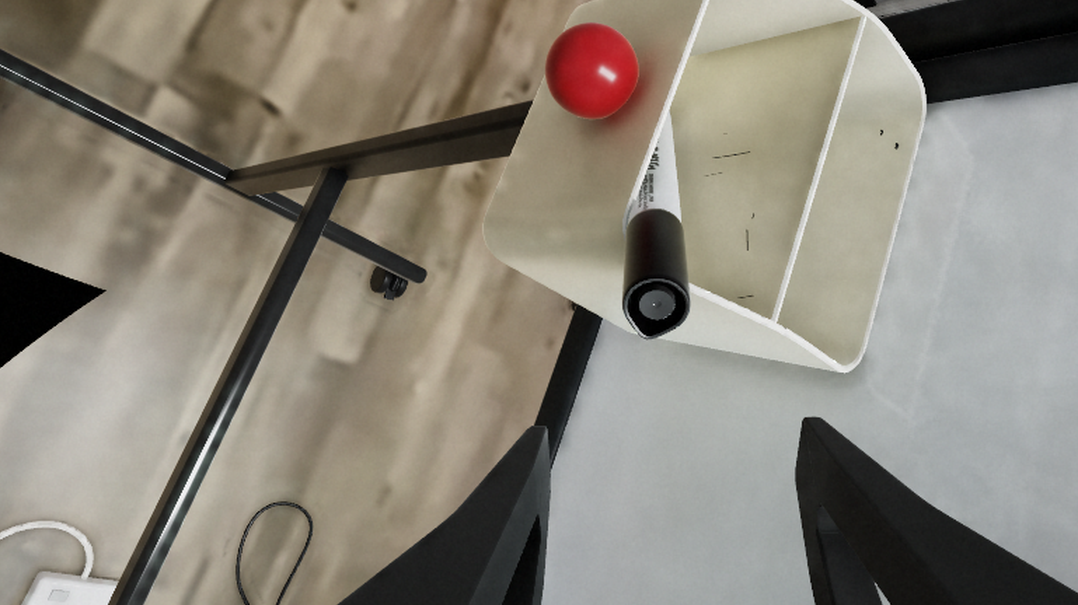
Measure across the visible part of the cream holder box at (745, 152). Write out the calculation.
Actual span ≈ 14.4 cm
Opposite edges: (534, 98), (905, 194)
Apparent span = √((905 - 534)² + (194 - 98)²) = 383 px
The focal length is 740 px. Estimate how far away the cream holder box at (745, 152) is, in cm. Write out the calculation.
Distance = focal length · actual span / apparent span = 740 · 14.4 / 383 = 27.8 cm
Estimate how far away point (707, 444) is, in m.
0.288
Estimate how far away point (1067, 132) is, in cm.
24.6
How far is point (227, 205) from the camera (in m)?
1.007
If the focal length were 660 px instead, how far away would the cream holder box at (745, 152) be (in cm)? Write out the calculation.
Distance = focal length · actual span / apparent span = 660 · 14.4 / 383 = 24.8 cm
